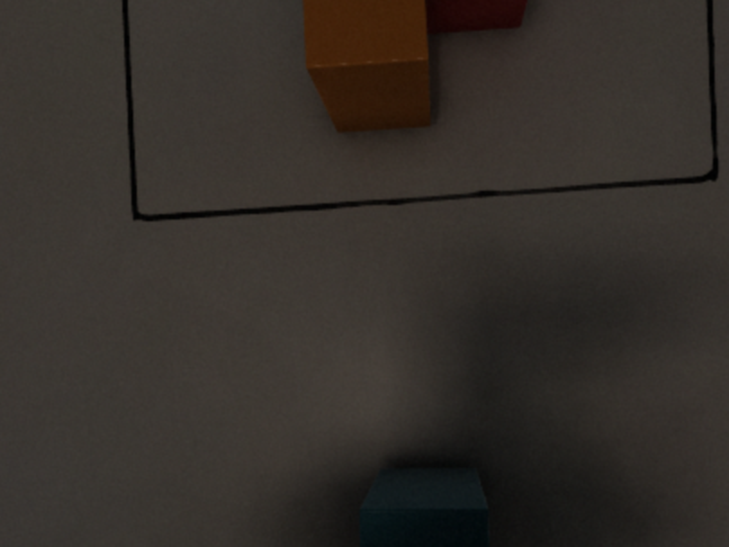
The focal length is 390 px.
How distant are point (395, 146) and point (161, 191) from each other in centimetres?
10.2

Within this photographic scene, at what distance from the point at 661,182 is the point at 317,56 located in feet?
0.460

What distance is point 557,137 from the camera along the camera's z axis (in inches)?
6.39

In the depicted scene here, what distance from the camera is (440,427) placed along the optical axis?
150 millimetres

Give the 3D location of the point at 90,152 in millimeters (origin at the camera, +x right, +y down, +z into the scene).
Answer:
(-113, -48, 202)

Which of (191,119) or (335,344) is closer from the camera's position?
(335,344)

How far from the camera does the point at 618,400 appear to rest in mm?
137

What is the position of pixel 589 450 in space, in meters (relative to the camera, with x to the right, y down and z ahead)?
(0.093, 0.073, 0.136)

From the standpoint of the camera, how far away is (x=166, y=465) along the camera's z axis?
0.170 metres

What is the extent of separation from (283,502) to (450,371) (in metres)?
0.089

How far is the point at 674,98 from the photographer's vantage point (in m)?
0.155

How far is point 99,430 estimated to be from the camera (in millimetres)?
178

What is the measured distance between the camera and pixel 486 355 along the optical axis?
0.151m

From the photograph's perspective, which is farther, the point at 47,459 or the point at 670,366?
the point at 47,459

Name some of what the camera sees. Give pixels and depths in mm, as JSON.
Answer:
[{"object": "blue block", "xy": [420, 535], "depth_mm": 108}]

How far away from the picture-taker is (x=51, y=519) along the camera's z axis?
0.176 m

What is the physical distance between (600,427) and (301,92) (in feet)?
0.621

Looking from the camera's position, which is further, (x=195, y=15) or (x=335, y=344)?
(x=195, y=15)
